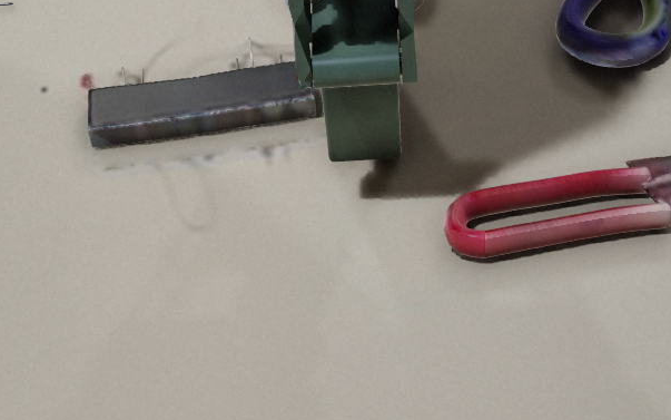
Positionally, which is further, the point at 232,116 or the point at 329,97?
the point at 232,116

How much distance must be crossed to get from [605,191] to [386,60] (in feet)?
0.277

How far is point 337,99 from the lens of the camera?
402 millimetres

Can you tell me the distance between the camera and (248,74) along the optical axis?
0.443 meters

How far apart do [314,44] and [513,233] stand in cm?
7.9

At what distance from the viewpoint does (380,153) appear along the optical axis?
16.62 inches

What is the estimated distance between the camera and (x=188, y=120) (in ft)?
1.417

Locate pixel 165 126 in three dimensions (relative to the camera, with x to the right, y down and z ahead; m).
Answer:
(-0.055, -0.027, 0.432)

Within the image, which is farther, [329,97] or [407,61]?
[329,97]

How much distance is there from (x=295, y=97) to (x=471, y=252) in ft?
0.278

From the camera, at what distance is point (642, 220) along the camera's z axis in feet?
1.278

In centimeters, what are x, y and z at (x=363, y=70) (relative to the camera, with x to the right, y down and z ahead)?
(0.8, -3.8, 36.4)

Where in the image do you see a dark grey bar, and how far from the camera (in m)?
(186,105), 0.435 m

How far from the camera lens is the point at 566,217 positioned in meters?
0.389

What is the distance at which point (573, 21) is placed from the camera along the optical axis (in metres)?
0.444

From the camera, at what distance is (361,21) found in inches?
14.70

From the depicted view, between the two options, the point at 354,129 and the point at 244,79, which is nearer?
the point at 354,129
